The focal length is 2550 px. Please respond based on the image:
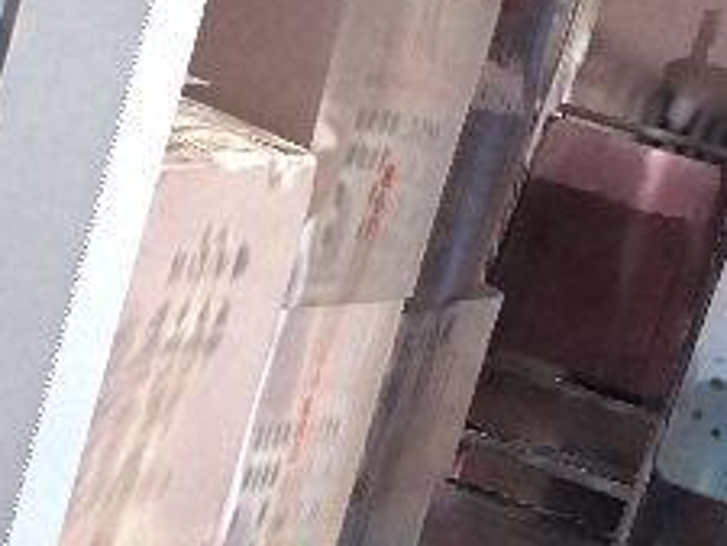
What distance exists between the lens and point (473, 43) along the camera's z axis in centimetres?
248.0

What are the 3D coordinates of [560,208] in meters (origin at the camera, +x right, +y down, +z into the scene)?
(0.322, -0.106, 4.163)

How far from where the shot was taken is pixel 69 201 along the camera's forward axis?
5.057 ft

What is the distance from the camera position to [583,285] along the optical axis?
412.9cm

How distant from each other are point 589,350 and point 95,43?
2652mm

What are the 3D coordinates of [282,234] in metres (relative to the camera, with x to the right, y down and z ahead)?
(-0.067, -0.032, 2.126)

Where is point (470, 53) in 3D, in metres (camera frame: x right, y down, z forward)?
(0.104, -0.213, 2.480)

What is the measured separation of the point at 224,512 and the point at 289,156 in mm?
371

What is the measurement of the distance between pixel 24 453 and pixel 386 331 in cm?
98.5

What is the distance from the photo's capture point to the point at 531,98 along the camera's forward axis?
289.7 cm

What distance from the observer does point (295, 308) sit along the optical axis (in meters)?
2.307

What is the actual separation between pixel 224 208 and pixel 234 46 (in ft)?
0.960

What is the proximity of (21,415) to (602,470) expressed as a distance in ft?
8.576

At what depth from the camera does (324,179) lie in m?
2.260

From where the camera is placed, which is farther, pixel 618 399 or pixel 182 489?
pixel 618 399

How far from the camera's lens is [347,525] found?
279.4 cm

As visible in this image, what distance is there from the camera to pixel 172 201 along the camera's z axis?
1.896 m

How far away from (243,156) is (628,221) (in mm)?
2165

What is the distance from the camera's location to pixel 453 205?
272.7 cm
